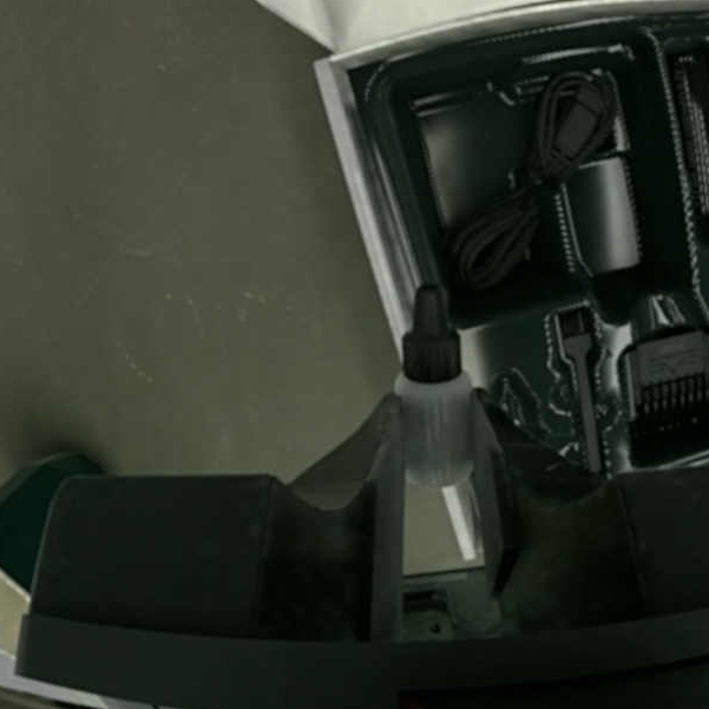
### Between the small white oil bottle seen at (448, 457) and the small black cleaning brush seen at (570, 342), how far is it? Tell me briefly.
Best guess: 3.6 inches.

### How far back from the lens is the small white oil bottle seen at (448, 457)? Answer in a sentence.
The depth is 5.5 inches.

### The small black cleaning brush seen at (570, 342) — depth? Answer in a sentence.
That's 7.8 inches.

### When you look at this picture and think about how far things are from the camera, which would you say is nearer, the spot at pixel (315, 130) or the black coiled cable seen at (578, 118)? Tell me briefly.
The black coiled cable seen at (578, 118), it seems.

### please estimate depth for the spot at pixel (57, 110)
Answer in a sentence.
I'd estimate 9.1 inches.

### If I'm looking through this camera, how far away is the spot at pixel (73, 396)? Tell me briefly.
Approximately 11.4 inches.

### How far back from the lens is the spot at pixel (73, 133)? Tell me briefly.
Around 9.3 inches.

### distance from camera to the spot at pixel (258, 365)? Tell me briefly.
Estimated at 10.6 inches.

